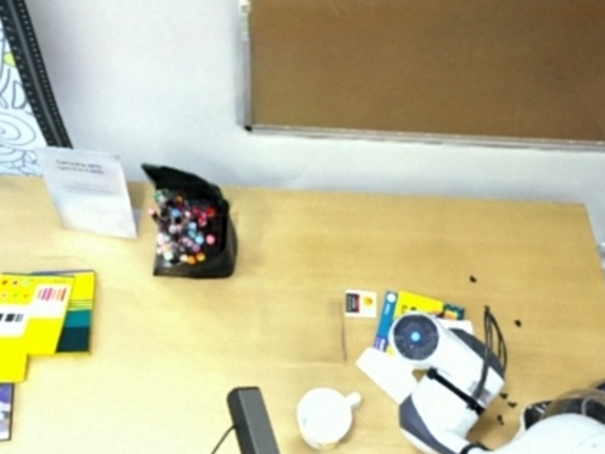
Input: For my lab report, what is the width of the white mug at column 317, row 424? Don't use digits.
Output: Ten centimetres.
Input: Find the depth of the white mug at column 317, row 424. Don't use digits.
Output: One hundred twenty-seven centimetres.
Input: please estimate depth for the yellow carton at column 3, row 345
Don't use digits.
Output: One hundred thirty-five centimetres.
